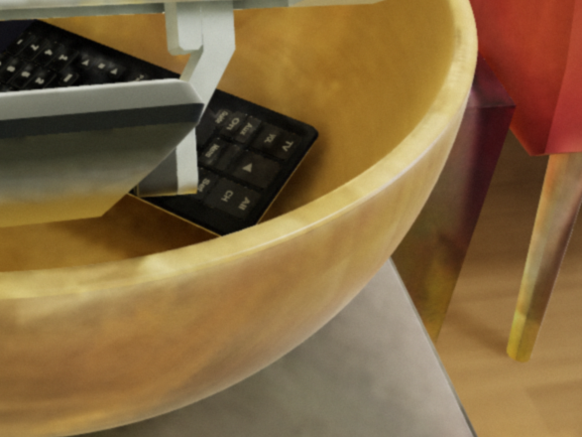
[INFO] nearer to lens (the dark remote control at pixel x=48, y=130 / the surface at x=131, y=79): The dark remote control at pixel x=48, y=130.
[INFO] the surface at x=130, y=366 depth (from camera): 19.5 cm.
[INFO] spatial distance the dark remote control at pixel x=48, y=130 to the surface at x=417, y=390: 23.2 cm.
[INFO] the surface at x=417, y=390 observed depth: 33.0 cm.
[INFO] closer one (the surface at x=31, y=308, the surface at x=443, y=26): The surface at x=31, y=308.
